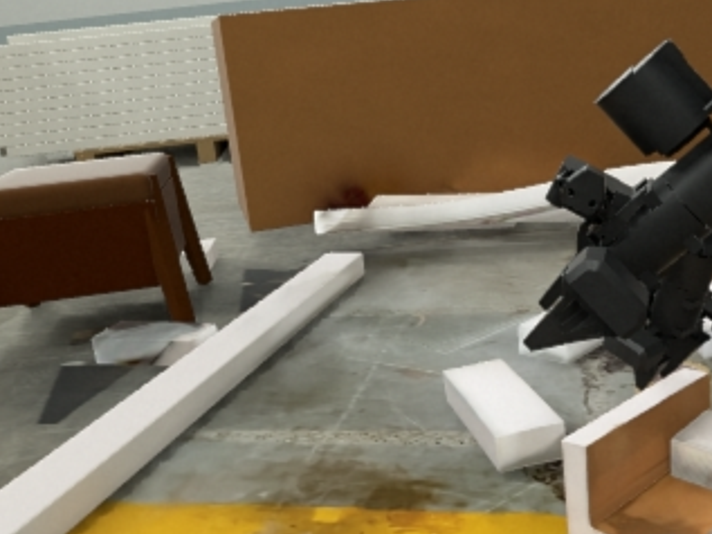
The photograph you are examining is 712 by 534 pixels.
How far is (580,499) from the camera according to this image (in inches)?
32.11

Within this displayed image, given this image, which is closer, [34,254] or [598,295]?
[598,295]

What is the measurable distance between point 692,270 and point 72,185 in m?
1.063

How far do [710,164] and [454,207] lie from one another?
4.322 feet

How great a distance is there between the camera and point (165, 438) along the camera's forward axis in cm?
116.4

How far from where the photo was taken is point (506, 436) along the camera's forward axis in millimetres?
982

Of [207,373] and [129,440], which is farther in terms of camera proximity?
[207,373]

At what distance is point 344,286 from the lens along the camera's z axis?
5.807ft

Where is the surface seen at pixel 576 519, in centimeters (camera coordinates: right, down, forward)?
(21.9, 25.1, 82.9)

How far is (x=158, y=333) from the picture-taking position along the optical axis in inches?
58.66

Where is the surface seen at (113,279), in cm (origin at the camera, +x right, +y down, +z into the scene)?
(-43.9, 2.2, 155.9)

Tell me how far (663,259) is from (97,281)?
1.173m

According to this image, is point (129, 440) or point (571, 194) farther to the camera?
point (129, 440)

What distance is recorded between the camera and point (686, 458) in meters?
0.864

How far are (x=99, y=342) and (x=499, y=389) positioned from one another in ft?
2.473

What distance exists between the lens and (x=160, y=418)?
45.43 inches

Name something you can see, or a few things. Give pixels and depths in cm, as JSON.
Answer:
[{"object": "brown stool", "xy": [21, 259], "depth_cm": 153.4}, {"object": "white block", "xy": [479, 404], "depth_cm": 106.1}, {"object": "long white strip", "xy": [126, 443], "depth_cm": 108.8}]

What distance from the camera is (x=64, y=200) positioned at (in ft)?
4.974
